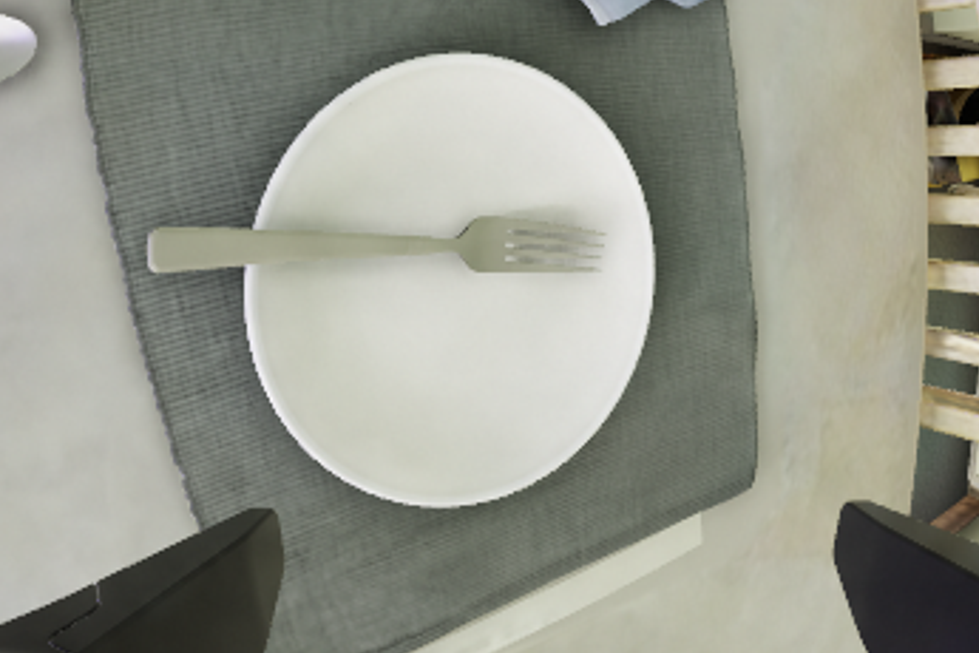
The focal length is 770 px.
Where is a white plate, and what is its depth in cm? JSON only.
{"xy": [520, 347], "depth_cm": 35.8}
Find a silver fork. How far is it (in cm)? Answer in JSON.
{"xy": [200, 248], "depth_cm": 25.2}
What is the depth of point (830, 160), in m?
0.457
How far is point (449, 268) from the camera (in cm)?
32.9
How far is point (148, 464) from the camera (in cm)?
29.2
